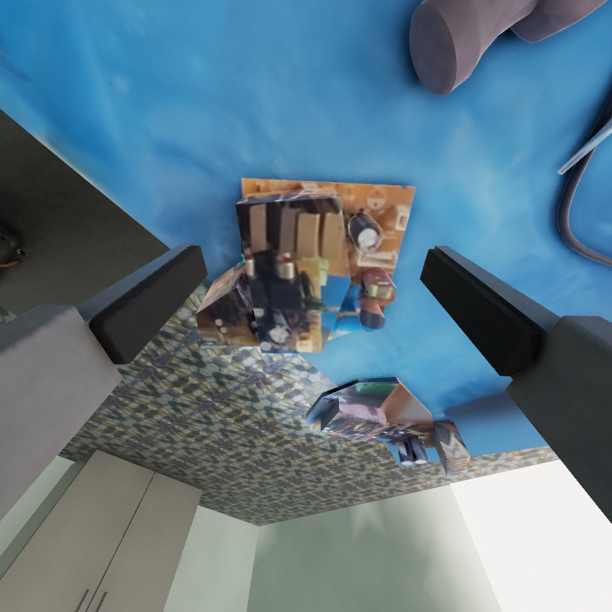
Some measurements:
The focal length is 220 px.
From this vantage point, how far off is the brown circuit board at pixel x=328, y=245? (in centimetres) 10.1cm
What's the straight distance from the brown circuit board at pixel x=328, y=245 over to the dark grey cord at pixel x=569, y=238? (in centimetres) 13.1cm
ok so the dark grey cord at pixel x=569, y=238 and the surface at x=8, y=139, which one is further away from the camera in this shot the surface at x=8, y=139
